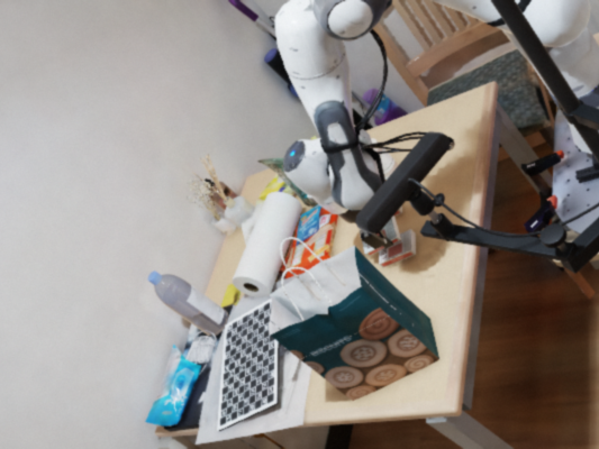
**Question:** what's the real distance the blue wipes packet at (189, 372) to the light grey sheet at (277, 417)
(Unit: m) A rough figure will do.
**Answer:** Around 0.3 metres.

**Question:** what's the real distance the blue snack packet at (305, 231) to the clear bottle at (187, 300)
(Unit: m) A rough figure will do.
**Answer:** Around 0.4 metres.

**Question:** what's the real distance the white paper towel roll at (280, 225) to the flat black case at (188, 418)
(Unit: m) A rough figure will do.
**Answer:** Around 0.5 metres.

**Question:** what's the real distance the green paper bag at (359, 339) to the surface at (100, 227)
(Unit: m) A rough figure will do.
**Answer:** Around 0.9 metres.

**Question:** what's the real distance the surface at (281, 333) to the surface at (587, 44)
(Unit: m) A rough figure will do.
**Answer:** Around 0.7 metres.

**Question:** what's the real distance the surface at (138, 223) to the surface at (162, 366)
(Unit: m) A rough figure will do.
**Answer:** Around 0.4 metres.

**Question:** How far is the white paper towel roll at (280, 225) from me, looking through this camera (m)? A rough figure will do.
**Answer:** Around 1.9 metres.

